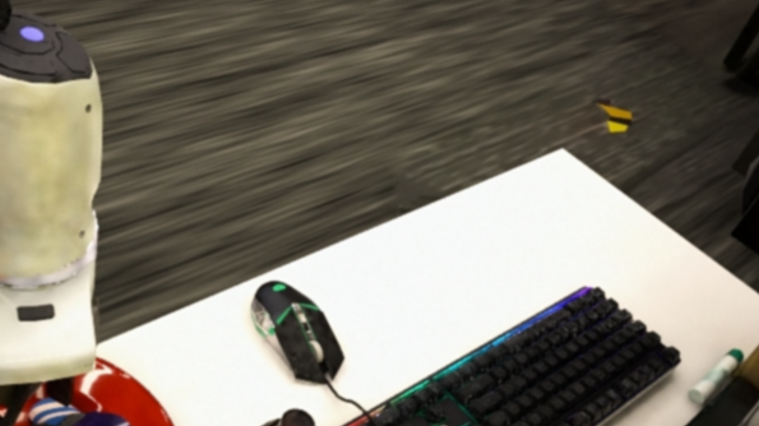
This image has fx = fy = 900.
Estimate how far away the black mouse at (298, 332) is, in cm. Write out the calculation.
True span ≈ 11.8 cm
Edge pixels: (261, 285), (334, 377)
Span in the image = √((334 − 261)² + (377 − 285)²) = 117 px
Depth = focal length × true span ÷ span in the image = 900 × 11.8 ÷ 117 = 90.8 cm
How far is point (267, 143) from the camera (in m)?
2.412
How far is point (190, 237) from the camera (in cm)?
206.4
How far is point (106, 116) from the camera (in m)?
2.331
